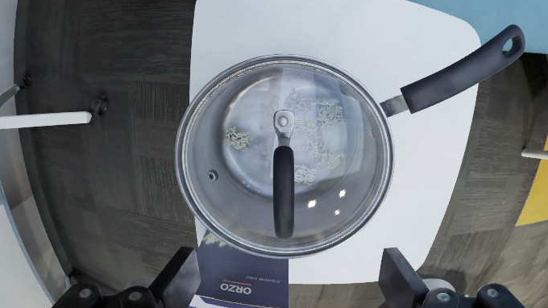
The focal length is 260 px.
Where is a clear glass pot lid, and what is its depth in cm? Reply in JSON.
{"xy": [251, 156], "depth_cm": 17.8}
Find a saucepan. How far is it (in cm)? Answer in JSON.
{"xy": [468, 74], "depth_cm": 15.6}
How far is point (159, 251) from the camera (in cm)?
110.6
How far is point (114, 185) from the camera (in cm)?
100.9
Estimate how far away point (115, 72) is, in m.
0.87
